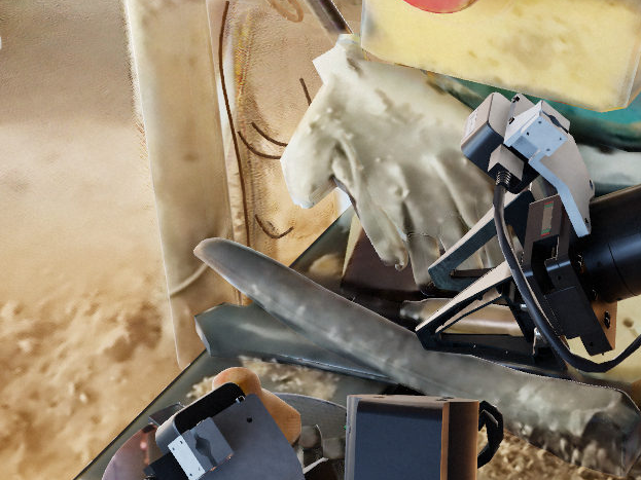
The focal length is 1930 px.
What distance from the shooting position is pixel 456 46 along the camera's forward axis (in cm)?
133.3

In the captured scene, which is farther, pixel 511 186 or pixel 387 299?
pixel 387 299

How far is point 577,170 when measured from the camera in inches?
40.71

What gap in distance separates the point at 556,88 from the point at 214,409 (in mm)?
509

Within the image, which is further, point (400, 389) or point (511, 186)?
point (400, 389)

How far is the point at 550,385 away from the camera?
127.2cm

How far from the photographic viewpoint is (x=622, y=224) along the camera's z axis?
101.7 cm

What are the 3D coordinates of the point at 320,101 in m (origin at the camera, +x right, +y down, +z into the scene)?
(0.000, -0.102, 1.423)

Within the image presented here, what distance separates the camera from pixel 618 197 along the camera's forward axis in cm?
102.9

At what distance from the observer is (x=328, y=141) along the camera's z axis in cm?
139.4

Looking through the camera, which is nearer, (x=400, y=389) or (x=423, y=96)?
(x=423, y=96)

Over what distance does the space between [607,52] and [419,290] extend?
245 mm

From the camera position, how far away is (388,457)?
787 mm

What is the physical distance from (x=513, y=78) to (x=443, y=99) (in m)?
0.09

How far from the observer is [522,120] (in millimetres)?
997

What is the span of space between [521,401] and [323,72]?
0.30 meters

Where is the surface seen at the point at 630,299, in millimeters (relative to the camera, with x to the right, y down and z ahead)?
(215, 41, 1344)
